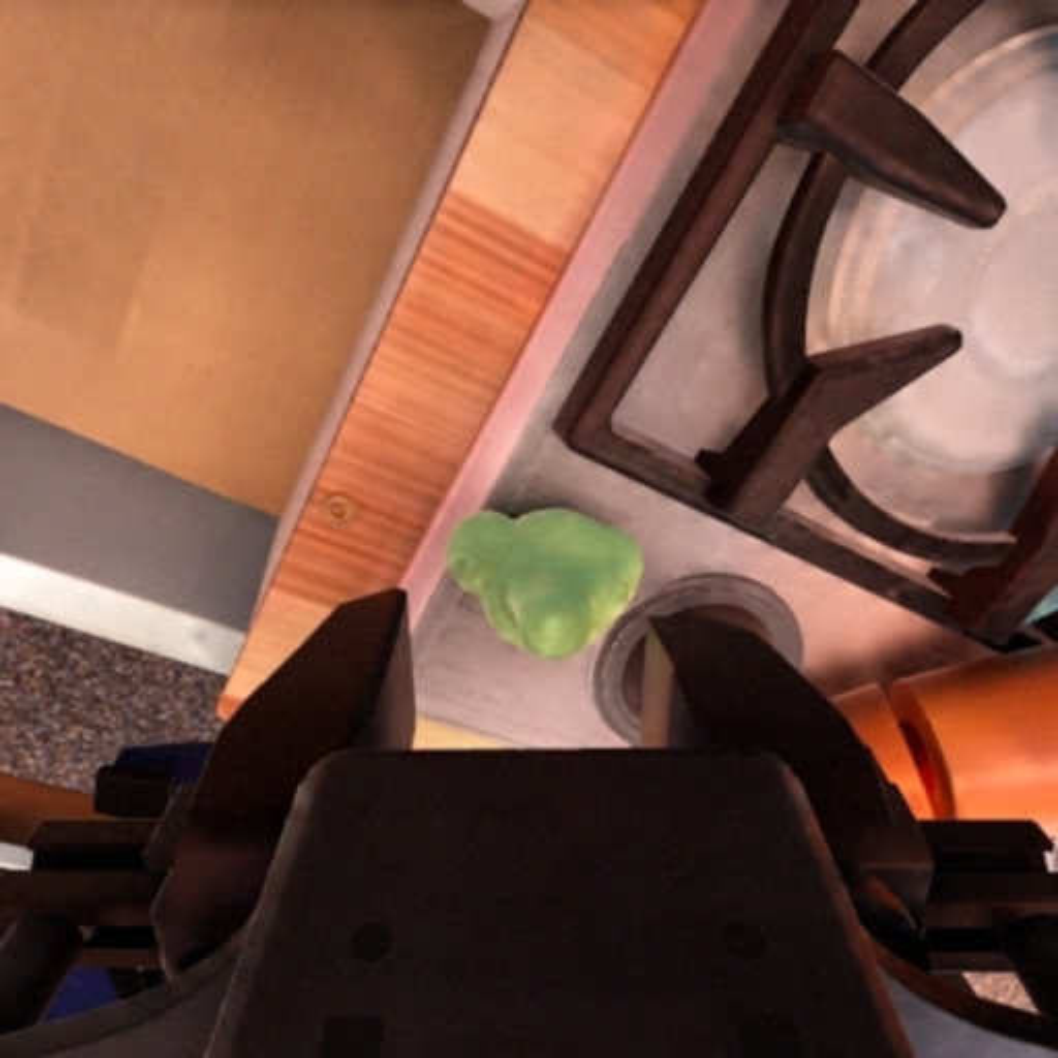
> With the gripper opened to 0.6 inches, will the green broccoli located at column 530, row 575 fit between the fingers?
No.
